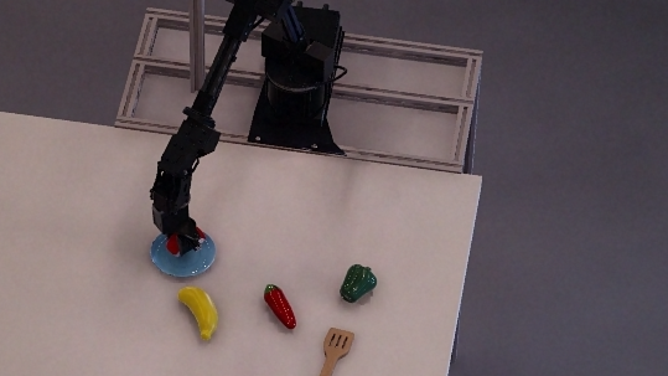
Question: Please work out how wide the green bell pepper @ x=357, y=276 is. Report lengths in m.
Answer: 0.05

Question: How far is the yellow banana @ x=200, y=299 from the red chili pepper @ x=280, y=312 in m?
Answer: 0.11

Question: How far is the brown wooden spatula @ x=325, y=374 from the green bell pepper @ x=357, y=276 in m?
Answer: 0.16

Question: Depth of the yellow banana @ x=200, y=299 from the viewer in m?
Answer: 4.33

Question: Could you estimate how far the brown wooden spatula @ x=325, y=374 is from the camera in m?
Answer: 4.28

